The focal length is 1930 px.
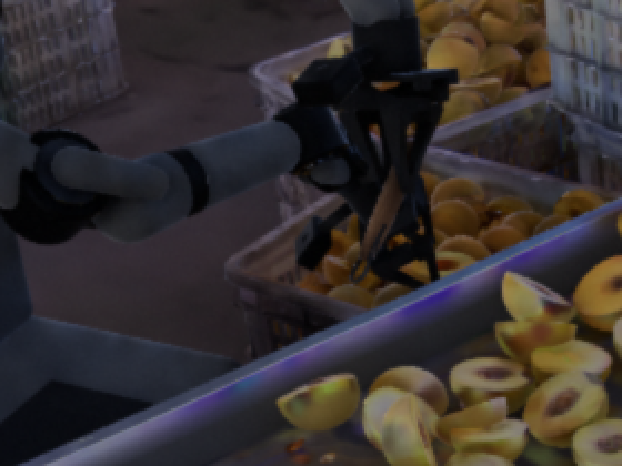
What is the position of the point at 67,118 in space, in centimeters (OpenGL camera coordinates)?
(-40.1, 18.8, -321.3)

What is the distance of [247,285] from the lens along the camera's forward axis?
2.111 meters

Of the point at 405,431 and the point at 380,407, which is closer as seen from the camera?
the point at 405,431

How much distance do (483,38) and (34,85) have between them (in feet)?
2.964

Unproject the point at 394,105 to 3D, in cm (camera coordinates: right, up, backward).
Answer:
(6.8, 10.4, -157.6)

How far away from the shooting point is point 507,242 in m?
2.144

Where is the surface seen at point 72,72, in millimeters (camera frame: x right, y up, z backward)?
(-392, 264, -3203)

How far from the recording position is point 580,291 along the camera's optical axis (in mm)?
1707

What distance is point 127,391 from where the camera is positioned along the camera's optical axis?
2.082 m

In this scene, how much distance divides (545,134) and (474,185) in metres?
0.272

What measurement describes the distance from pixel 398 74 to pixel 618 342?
0.958 ft

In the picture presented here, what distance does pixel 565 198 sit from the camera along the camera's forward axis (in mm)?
2147

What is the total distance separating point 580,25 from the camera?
7.547ft

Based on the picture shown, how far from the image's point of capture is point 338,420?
158.2cm

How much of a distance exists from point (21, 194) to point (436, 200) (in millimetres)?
712

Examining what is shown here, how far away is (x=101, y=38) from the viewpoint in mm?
3223

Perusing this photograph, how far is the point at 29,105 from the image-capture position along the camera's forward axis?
10.364 feet

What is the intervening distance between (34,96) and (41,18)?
5.01 inches

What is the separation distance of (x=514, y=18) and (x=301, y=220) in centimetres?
54.3
